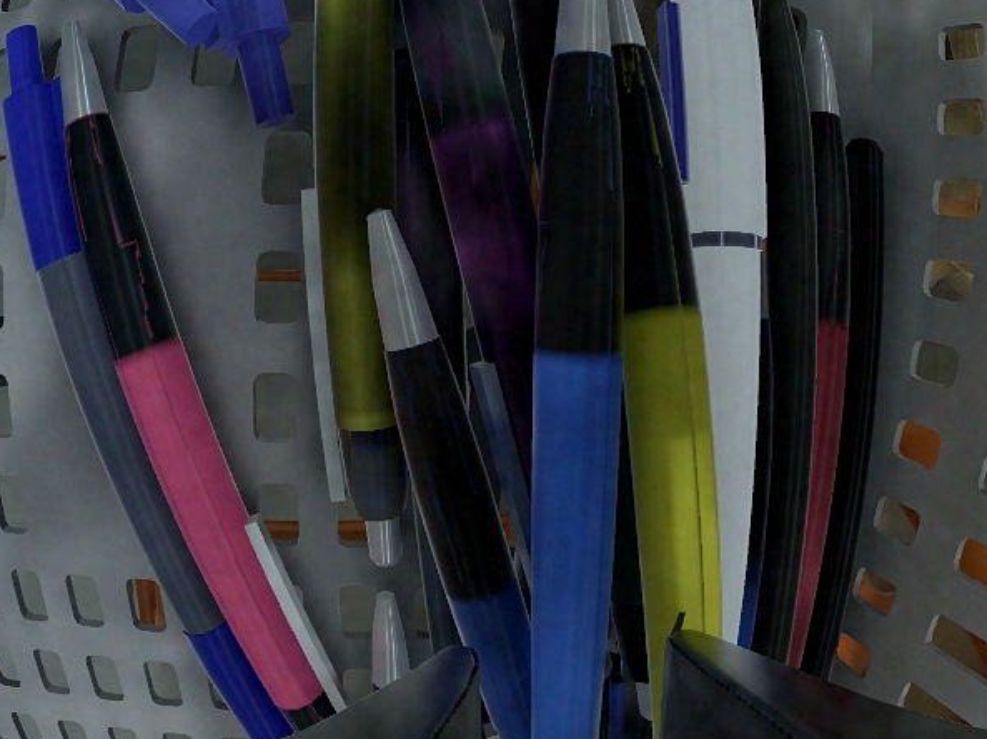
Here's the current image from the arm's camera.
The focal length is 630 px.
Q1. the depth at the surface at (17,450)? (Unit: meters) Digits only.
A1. 0.083

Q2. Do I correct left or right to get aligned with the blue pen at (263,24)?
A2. left

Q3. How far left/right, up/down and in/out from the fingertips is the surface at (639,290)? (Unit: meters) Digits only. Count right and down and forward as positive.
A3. [0.009, -0.044, 0.016]

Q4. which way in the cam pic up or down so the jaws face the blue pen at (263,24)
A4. up

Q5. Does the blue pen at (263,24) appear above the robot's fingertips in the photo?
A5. yes

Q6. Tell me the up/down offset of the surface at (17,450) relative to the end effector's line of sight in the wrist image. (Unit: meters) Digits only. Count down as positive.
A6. -0.023

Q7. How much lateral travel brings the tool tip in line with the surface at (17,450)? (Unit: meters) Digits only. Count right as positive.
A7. -0.094

